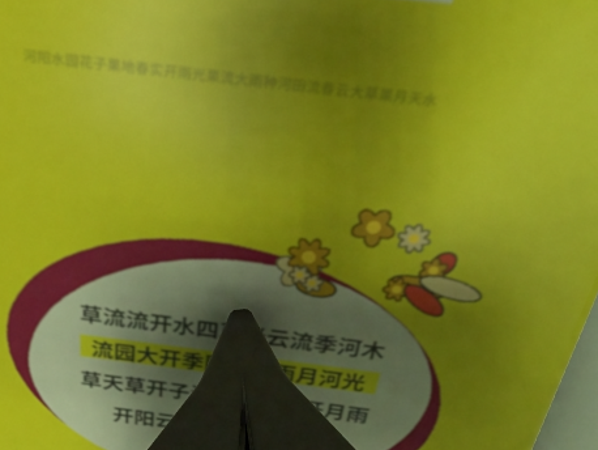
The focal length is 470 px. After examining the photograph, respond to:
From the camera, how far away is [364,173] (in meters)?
0.10

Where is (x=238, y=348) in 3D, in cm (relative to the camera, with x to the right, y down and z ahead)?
(-1.2, 2.4, 9.5)

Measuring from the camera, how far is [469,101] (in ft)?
0.33

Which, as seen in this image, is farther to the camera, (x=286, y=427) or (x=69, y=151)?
(x=69, y=151)

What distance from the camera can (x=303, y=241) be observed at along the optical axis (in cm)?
11.1

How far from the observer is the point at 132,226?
0.350ft

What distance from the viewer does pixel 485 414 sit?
13.6cm

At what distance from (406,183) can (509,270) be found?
0.03 meters

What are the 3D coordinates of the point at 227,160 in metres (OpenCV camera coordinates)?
(-0.016, -0.014, 0.101)

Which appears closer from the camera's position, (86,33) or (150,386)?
(86,33)

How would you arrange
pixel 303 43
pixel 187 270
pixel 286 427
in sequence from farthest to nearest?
pixel 187 270 > pixel 303 43 > pixel 286 427

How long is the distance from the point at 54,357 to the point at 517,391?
0.394 feet

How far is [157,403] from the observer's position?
0.425 feet

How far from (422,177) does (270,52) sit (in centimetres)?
4.2

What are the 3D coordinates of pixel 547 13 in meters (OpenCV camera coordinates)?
(0.047, -0.041, 0.094)

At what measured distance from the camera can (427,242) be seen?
11.3cm

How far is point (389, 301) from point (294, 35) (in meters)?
0.07

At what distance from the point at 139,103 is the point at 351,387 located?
9.0cm

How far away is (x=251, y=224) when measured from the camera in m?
0.11

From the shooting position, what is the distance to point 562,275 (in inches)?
4.68

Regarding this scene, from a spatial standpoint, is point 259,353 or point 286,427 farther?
point 259,353

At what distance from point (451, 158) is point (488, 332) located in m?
0.05

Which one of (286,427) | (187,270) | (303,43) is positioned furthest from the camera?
(187,270)
